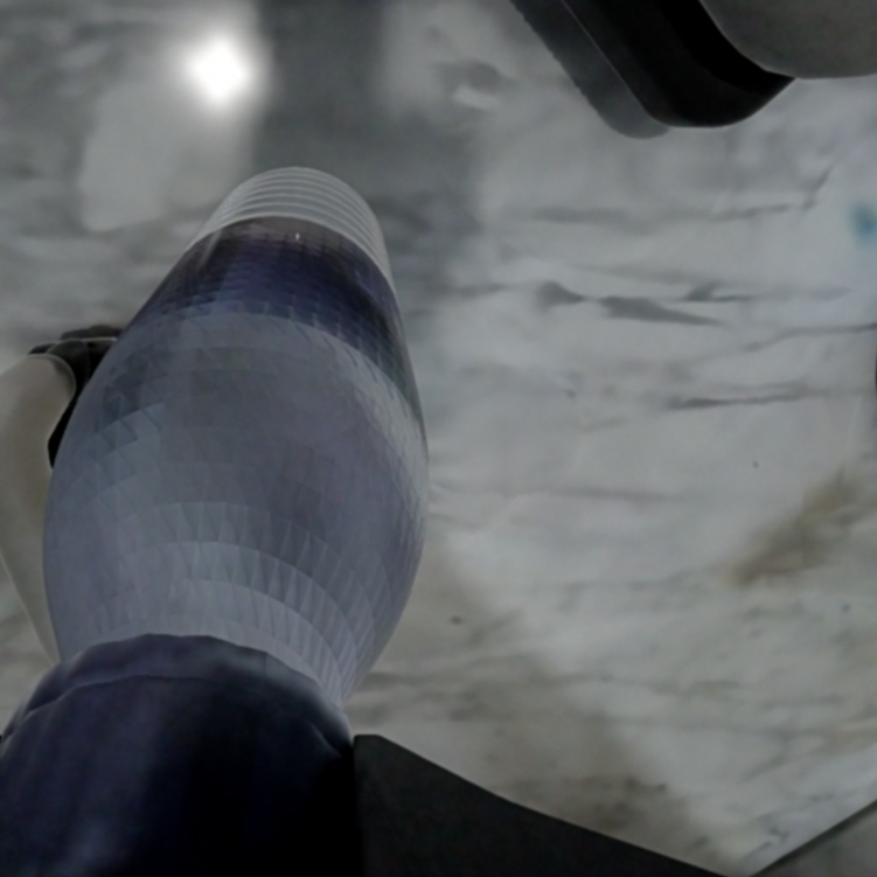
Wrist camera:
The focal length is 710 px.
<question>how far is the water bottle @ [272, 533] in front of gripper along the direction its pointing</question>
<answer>8mm</answer>
